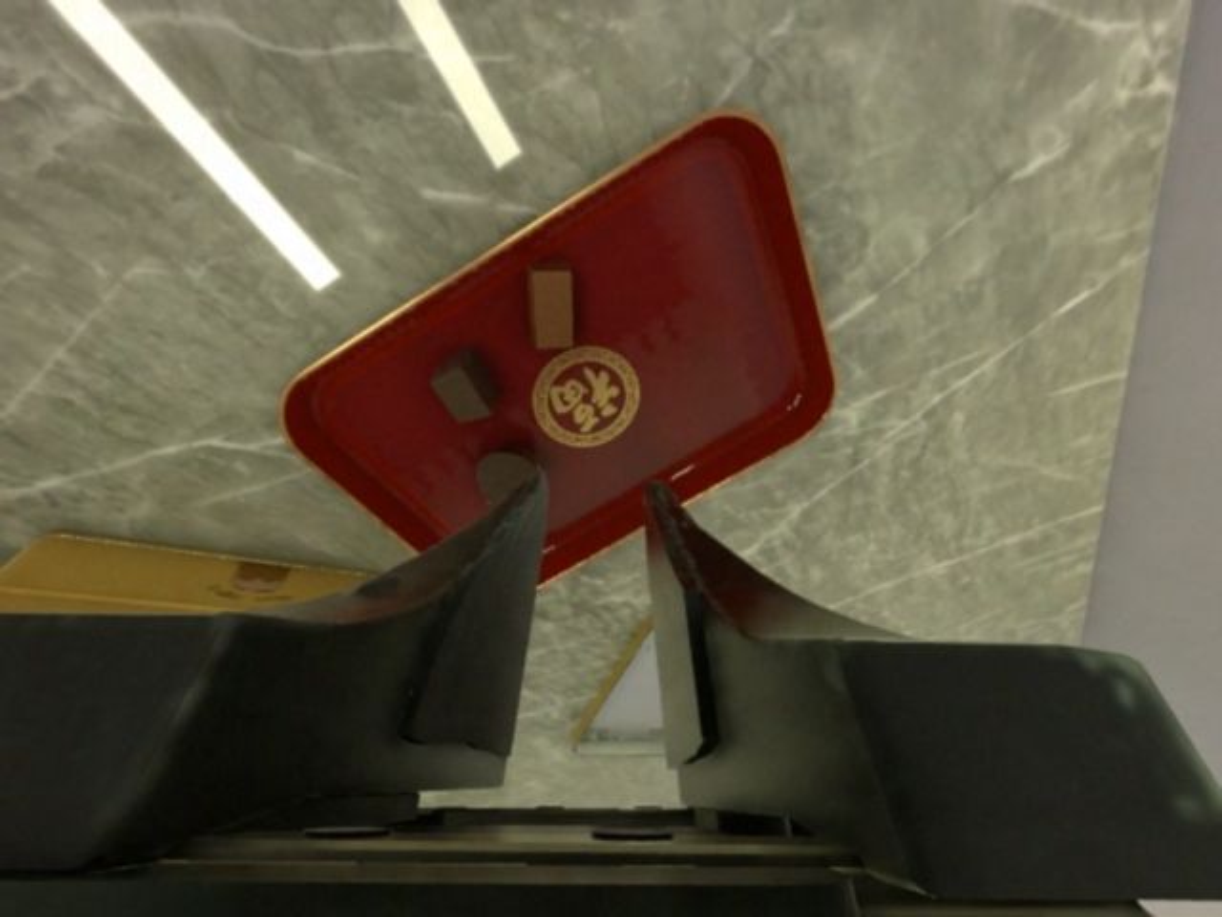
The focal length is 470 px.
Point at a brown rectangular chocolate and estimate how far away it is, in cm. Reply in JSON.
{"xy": [556, 300], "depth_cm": 20.2}
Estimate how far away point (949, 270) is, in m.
0.255
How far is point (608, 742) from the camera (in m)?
0.428
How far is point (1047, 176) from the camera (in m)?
0.239
